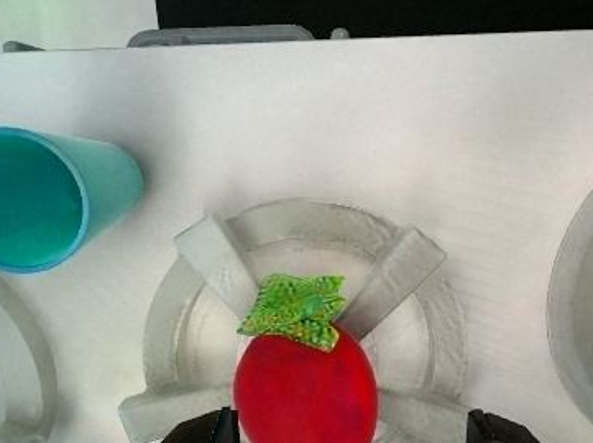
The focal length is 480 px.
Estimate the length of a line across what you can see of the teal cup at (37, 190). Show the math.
True span ≈ 4.0 cm
Edge pixels: (24, 273), (47, 133)
Span in the image = sqrt((47 - 24)^2 + (273 - 133)^2) = 142 px
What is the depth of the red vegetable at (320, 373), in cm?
15.4
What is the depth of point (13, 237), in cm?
14.6
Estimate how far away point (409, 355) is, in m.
0.203
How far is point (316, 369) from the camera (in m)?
0.143
